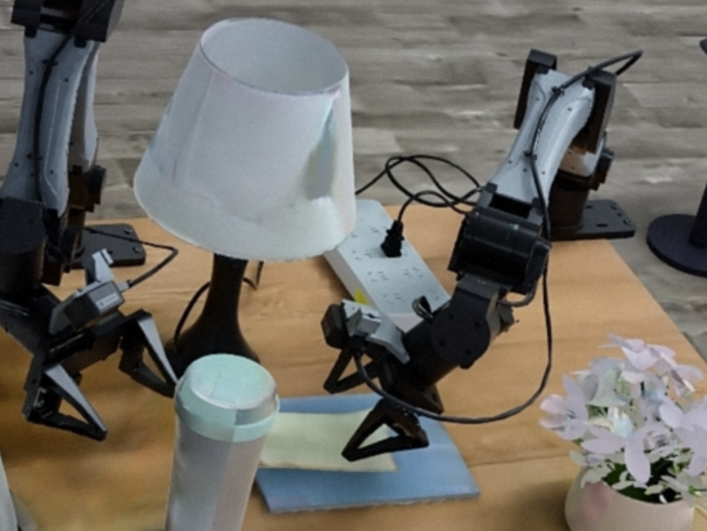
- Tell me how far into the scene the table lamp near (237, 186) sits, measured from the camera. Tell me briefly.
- Roughly 6.5 feet from the viewpoint.
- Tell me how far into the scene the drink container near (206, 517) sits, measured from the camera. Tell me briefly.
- 6.2 feet, roughly.
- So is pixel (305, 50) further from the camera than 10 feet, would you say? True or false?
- false
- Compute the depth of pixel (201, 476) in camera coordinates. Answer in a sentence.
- It's roughly 6.1 feet from the lens.
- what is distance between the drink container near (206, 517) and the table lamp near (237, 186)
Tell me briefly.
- approx 1.0 feet
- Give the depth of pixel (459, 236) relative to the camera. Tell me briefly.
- Somewhere near 6.6 feet.
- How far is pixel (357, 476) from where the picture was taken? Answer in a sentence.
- It's roughly 6.8 feet from the lens.
